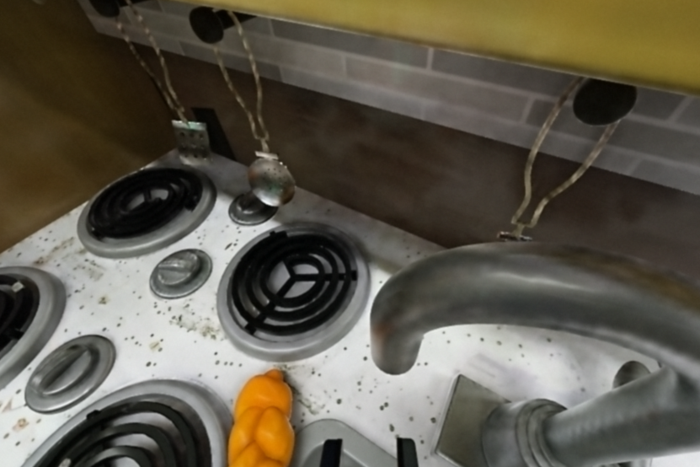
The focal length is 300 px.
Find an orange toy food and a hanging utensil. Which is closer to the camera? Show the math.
Orange toy food: pixel (250, 456), depth ≈ 17.1 cm
Hanging utensil: pixel (607, 132), depth ≈ 11.8 cm
Depths: 11.8 < 17.1
Closer: hanging utensil
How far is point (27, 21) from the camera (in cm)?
25.7
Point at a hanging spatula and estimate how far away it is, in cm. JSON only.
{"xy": [182, 124], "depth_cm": 26.5}
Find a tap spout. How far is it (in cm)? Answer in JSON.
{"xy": [599, 298], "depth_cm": 5.5}
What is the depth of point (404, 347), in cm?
9.4
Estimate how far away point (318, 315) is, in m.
0.234
